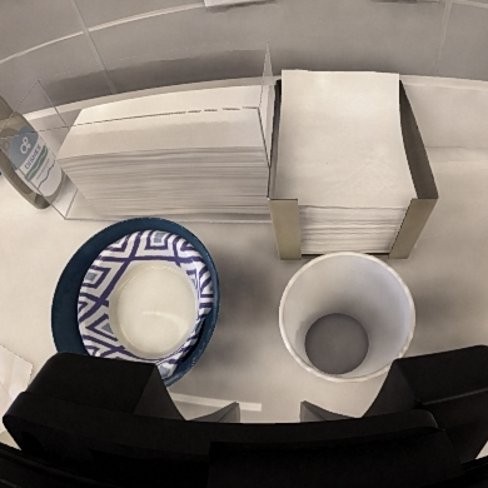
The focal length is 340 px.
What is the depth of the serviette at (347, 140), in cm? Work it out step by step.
Real size ≈ 12.5 cm
Edge pixels: (277, 139), (402, 141)
Size in pixels = √((402 − 277)² + (141 − 139)²) = 125 px
Distance = focal length × real size ÷ size in pixels = 340 × 12.5 ÷ 125 = 34.0 cm
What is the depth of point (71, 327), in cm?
28.6
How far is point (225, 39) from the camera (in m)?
0.334
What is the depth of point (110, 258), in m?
0.325
